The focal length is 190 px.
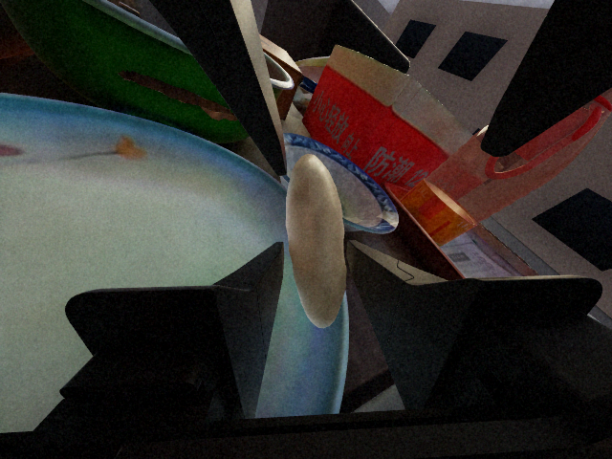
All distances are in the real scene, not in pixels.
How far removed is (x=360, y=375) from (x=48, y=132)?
0.273 meters

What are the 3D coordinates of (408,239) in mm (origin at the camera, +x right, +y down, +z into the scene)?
(169, 17, 305)

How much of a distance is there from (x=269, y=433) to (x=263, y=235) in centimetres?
14.0

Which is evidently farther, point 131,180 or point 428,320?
point 131,180

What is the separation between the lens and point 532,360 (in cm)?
3.2

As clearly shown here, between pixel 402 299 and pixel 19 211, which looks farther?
pixel 19 211

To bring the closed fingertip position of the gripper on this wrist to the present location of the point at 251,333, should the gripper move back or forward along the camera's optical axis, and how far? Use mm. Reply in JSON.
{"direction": "back", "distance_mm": 56}

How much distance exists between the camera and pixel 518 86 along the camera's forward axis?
0.222 feet

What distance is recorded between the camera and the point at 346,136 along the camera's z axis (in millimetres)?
338

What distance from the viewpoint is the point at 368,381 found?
134mm

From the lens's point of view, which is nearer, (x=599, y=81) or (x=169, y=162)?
(x=599, y=81)

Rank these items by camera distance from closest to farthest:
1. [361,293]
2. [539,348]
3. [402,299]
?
[539,348] → [402,299] → [361,293]

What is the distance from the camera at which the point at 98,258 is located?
102 mm

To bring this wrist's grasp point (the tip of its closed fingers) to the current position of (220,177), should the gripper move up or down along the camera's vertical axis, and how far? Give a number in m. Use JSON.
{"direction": "up", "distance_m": 0.064}

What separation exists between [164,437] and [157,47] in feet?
0.682

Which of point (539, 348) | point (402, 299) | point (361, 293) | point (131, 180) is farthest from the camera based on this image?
point (131, 180)

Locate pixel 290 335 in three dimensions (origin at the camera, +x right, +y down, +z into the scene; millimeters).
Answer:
(-10, 68, 119)

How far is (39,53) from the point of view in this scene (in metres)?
0.143

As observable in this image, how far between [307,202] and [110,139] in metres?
0.186

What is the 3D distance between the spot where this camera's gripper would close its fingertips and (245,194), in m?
0.112

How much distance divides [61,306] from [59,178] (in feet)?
0.296

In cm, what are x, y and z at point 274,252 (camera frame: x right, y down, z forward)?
(-1.5, 1.1, 8.8)

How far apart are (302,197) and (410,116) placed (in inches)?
12.26

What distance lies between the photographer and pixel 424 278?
62mm

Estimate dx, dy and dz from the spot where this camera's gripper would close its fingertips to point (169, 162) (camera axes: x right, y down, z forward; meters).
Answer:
(-0.129, -0.073, 0.056)

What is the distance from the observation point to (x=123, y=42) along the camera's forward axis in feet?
0.415

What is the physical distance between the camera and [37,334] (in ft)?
0.251
